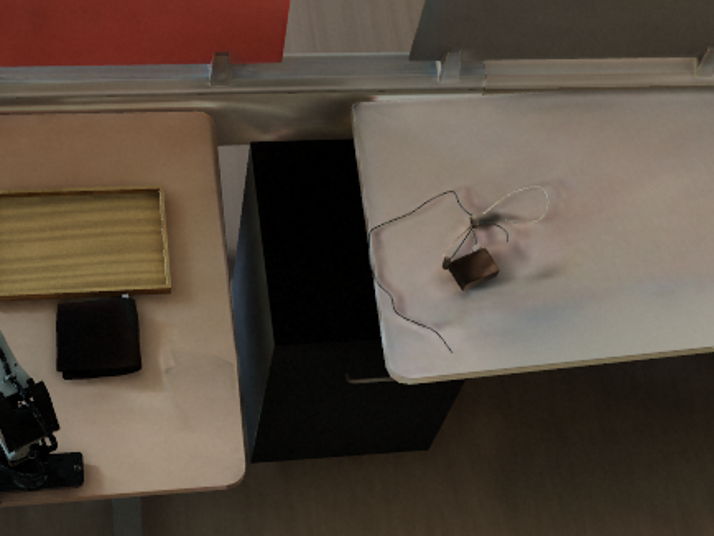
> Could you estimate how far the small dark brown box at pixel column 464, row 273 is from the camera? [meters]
~2.75 metres
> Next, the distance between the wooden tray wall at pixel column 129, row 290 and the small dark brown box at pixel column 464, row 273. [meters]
~0.71 metres
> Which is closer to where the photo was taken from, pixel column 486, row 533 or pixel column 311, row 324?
Pixel column 311, row 324
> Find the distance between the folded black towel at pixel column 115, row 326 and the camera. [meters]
~2.58 metres
